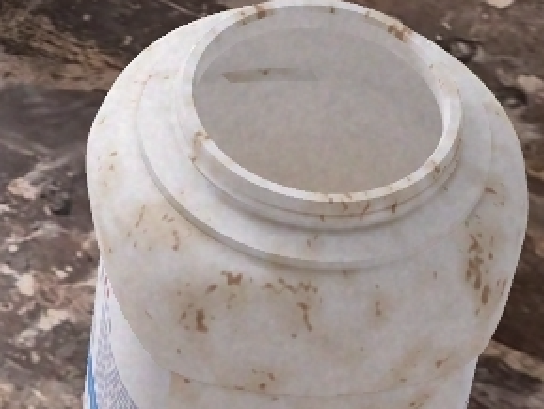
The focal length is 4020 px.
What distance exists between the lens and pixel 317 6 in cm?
118.3

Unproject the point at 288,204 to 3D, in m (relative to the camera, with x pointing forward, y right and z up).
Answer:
(1.132, 0.005, 0.000)

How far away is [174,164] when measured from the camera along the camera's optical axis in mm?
1150

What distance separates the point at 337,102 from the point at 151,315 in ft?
0.418

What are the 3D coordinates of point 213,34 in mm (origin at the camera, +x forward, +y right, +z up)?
(1170, -17, 49)

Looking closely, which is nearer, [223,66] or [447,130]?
[447,130]

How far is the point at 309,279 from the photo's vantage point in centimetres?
113.4

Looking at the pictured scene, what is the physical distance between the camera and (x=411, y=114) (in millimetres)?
1243

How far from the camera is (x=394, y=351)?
1146 mm

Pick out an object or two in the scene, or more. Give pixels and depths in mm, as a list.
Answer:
- white plastic jar (243, 408): 1164 mm

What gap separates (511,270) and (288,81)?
11.2 cm

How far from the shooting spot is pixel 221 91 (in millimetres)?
1239

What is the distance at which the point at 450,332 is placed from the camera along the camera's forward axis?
115.4 cm

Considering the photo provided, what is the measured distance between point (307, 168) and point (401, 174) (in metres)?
0.032

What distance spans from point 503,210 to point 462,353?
43mm

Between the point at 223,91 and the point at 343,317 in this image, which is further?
the point at 223,91

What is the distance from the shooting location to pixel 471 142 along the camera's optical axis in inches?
45.99
